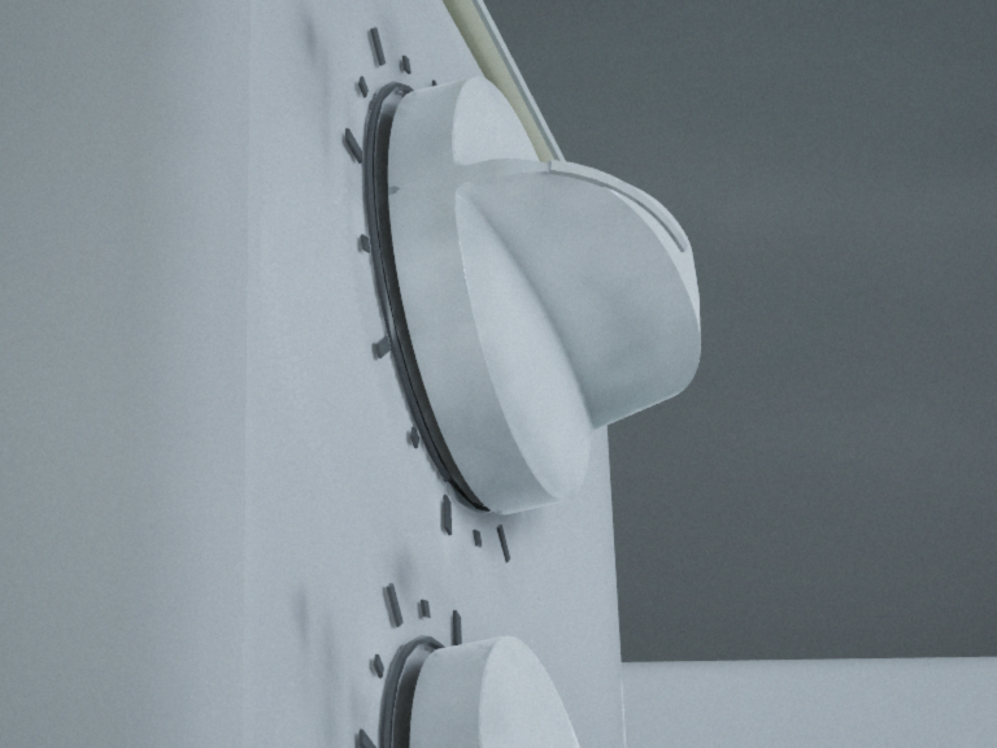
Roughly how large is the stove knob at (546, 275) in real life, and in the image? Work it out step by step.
Actual span ≈ 4.3 cm
Endpoints: (508, 101), (588, 460)
Span in the image = √((588 − 508)² + (460 − 101)²) = 368 px
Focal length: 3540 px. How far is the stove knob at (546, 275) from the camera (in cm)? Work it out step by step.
Distance from the camera = focal length × actual span / span in the image = 3540 × 4.3 / 368 = 41.4 cm
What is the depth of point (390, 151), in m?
0.39
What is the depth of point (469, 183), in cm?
38.7
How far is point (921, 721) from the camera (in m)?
0.59
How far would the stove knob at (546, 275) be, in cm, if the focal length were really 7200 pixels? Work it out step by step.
Distance from the camera = focal length × actual span / span in the image = 7200 × 4.3 / 368 = 84.1 cm
